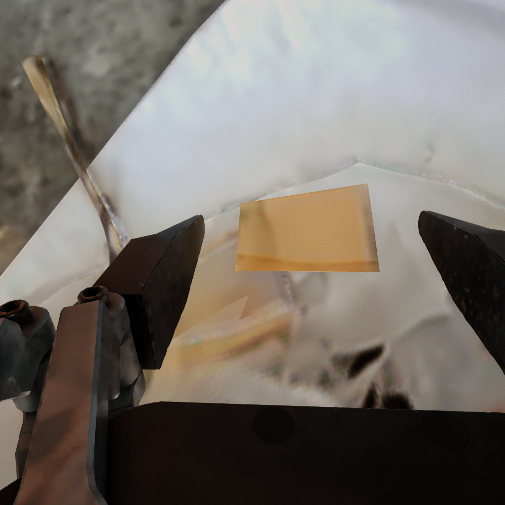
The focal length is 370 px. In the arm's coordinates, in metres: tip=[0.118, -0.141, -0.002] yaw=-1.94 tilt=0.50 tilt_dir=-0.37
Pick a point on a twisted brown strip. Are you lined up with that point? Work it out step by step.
Twisted brown strip: at (37, 77)
Where the gripper would land: (307, 217)
Gap right in the image ≈ -0.128 m
Gap up in the image ≈ 0.075 m
Image right, in the arm's axes = (cos(yaw), sin(yaw)) = (cos(-1.94), sin(-1.94)) = (-0.361, -0.933)
Image up, in the arm's axes = (-sin(yaw), cos(yaw)) = (0.933, -0.361)
Move = gap right · image right + gap up · image up = -0.128 · (-0.361, -0.933) + 0.075 · (0.933, -0.361) = (0.116, 0.092) m
Target = tip + move = (0.118, -0.141) + (0.116, 0.092) = (0.234, -0.049) m
Distance to move = √(0.116² + 0.092²) = 0.148 m
Lined up (within 0.02 m)? 0.148 ≥ 0.02, so no
